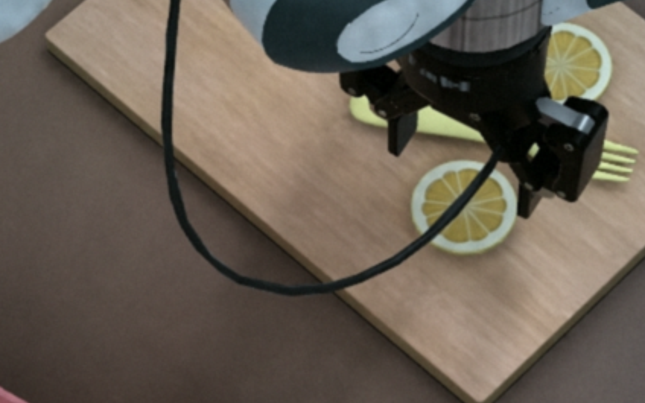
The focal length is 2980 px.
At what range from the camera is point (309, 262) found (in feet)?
5.237

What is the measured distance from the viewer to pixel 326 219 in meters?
1.606

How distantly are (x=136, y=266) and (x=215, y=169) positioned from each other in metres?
0.069

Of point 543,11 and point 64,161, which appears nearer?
point 543,11

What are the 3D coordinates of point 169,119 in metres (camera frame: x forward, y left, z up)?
(1.325, 0.068, 0.037)

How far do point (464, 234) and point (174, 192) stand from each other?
0.949 feet

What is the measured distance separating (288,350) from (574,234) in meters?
0.166

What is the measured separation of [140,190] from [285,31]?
387mm

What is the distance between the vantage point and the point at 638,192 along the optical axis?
161.1 centimetres

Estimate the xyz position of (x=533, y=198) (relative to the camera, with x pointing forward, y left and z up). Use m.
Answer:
(1.539, -0.109, 0.002)

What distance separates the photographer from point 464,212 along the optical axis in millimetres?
1602

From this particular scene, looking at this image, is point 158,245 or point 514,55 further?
point 158,245

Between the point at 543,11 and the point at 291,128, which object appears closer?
the point at 543,11

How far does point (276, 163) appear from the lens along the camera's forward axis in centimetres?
162.5

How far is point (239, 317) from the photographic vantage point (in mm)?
1596

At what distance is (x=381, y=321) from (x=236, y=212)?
4.34 inches

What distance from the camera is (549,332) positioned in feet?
5.149

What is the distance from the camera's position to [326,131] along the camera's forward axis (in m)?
1.634

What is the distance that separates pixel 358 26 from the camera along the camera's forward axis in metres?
1.268

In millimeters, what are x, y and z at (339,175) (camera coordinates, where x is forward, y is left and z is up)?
(1620, -10, 14)

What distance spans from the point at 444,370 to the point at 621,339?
9.9 cm
